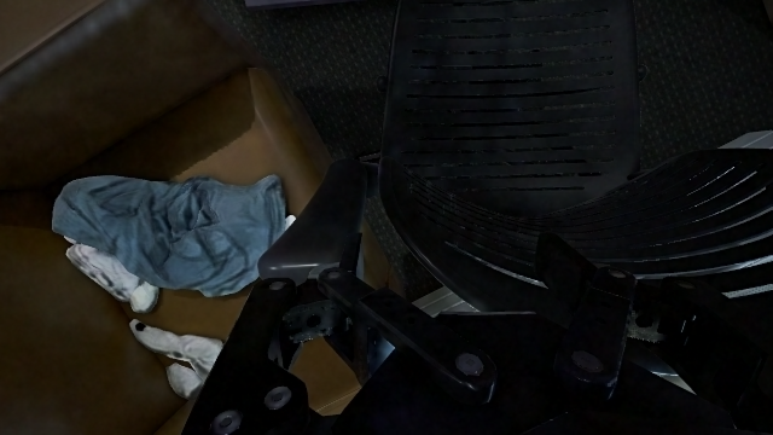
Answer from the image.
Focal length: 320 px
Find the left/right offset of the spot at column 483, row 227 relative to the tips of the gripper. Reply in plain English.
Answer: 2.7 inches to the right, more or less.
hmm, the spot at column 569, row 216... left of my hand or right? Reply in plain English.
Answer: Pretty sure it's right.
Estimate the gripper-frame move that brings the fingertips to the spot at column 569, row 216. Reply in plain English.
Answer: The fingertips will meet the spot at column 569, row 216 after a gripper-frame move of 8.6 inches to the right, 3.3 inches down and 9.8 inches forward.
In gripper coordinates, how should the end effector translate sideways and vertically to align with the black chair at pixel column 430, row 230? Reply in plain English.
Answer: The in-plane displacement from the gripper axis to the black chair at pixel column 430, row 230 amounts to 0.1 inches to the right and 1.0 inches down.
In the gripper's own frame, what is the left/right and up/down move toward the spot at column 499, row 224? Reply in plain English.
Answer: In the gripper's own frame, pointing the fingers straight at the spot at column 499, row 224 calls for a shift of 3.7 inches to the right and 2.5 inches down.
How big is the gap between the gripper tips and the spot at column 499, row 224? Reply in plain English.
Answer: I'd put it at 8.1 inches.
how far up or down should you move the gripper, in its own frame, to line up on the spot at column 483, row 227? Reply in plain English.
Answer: The up/down offset of the spot at column 483, row 227 from the tool axis, in the end effector's frame, is 2.1 inches down.
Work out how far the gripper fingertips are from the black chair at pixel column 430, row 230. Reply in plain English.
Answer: Around 3.0 inches to the black chair at pixel column 430, row 230.
